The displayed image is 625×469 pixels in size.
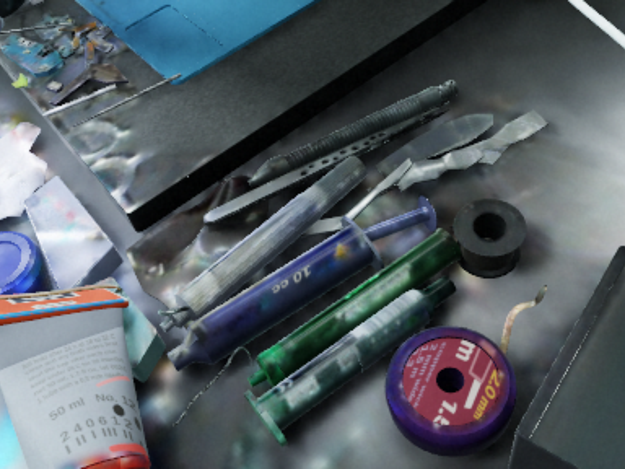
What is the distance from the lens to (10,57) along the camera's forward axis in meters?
0.425

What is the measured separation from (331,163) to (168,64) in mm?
119

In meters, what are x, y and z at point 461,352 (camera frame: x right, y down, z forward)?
(0.057, 0.045, 0.278)

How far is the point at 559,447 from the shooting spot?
0.220 meters

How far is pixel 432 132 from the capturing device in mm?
369

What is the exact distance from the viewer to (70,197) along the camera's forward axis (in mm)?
359

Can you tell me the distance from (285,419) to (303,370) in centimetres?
2.0

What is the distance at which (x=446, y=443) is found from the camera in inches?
10.21

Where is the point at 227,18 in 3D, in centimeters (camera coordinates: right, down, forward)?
(-5.0, -12.5, 42.4)

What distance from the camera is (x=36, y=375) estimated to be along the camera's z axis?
0.271 metres

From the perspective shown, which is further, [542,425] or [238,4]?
[238,4]

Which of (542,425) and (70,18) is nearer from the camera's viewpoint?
(542,425)

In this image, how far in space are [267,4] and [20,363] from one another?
25.3 centimetres

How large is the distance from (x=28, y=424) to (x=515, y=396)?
17.5cm

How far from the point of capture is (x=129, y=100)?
39.0 centimetres

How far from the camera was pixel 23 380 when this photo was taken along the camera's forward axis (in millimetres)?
269

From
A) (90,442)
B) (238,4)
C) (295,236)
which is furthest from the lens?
(238,4)
